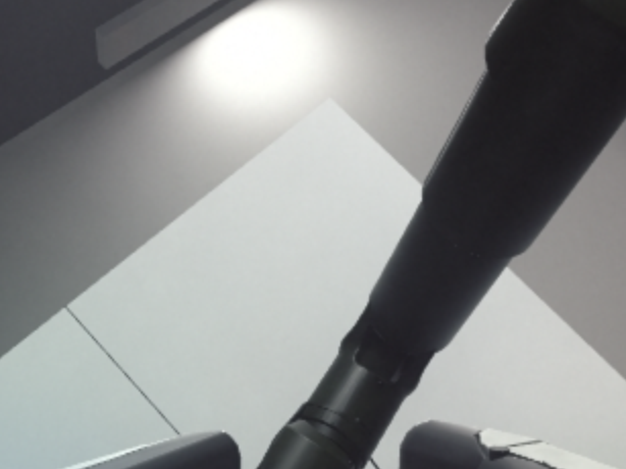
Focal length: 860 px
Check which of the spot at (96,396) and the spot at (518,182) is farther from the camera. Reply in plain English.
The spot at (96,396) is further away.
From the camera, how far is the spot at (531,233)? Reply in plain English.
That's 0.586 meters.
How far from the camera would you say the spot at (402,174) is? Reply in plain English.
It's 1.035 meters away.
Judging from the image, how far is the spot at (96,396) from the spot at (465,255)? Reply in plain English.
They're about 0.482 meters apart.
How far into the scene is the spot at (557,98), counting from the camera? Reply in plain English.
Approximately 0.488 meters.
